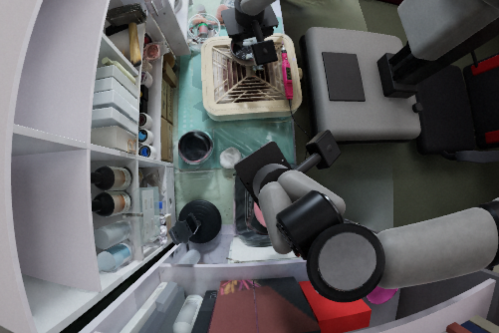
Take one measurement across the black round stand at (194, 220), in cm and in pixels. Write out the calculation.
Real size ≈ 11.1 cm
Edge pixels: (194, 200), (195, 243)
Apparent size = √((195 - 194)² + (243 - 200)²) = 43 px
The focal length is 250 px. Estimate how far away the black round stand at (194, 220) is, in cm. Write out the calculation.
Distance = focal length · real size / apparent size = 250 · 11.1 / 43 = 64.5 cm
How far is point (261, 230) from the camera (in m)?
0.57
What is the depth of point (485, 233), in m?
0.12
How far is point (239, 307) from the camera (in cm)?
30.2
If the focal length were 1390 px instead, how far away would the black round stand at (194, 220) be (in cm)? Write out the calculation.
Distance = focal length · real size / apparent size = 1390 · 11.1 / 43 = 358.8 cm
